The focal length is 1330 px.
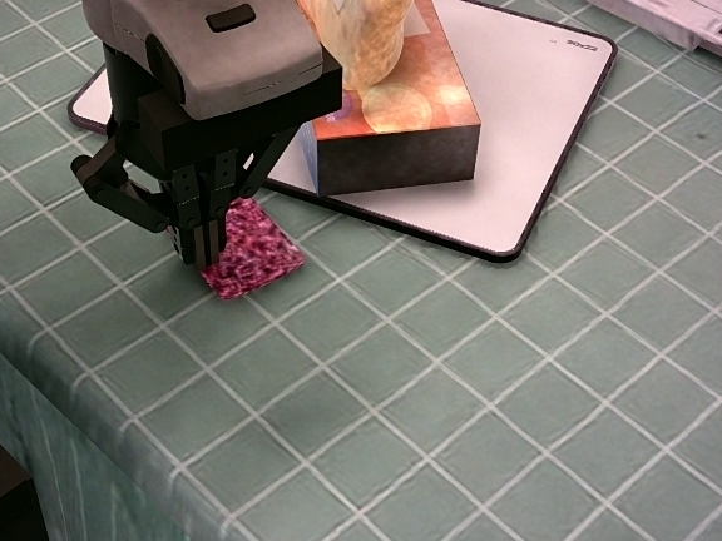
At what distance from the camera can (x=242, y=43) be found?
22.41 inches

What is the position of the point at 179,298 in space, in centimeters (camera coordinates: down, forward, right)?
(1.6, 74.0, -10.1)

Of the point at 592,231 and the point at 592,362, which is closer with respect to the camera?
the point at 592,362

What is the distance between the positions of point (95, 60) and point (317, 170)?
202mm

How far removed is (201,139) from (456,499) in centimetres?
21.9

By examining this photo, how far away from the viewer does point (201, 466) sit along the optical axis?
66.5cm

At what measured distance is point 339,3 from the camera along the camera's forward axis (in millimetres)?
781

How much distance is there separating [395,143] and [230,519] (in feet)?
0.794

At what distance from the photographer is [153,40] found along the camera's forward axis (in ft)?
1.866

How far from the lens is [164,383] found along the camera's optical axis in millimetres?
700

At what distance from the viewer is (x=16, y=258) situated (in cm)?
75.7

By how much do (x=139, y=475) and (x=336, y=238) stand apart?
18.5cm

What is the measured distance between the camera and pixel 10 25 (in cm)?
90.2

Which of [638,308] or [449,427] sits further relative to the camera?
[638,308]

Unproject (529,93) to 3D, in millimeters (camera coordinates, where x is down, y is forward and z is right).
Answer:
(-114, 859, 108)

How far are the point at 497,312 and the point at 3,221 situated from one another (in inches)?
11.46

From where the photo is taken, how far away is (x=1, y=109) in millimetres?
844

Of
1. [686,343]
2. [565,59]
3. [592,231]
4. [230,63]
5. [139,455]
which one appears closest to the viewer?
[230,63]

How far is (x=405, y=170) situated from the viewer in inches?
30.88

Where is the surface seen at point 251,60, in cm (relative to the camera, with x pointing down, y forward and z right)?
(-8.9, 56.6, -4.7)

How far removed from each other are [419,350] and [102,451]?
0.578 ft

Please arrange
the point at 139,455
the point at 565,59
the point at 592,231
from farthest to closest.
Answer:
the point at 565,59
the point at 592,231
the point at 139,455

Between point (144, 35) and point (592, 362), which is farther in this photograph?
point (592, 362)
